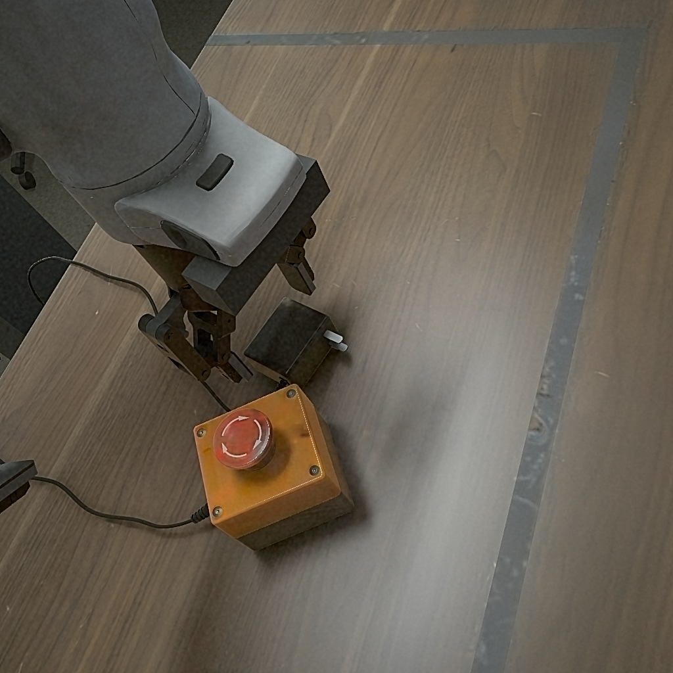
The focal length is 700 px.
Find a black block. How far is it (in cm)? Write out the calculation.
Location: (301, 349)
Opposite edges: (264, 374), (325, 314)
Apparent span = √((325 − 264)² + (374 − 314)²) = 86 px
Real span ≈ 6.6 cm
Distance from the camera = focal length × real span / apparent span = 700 × 6.6 / 86 = 53.7 cm
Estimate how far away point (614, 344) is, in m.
0.47
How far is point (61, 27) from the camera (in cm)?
27.4
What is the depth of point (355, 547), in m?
0.45
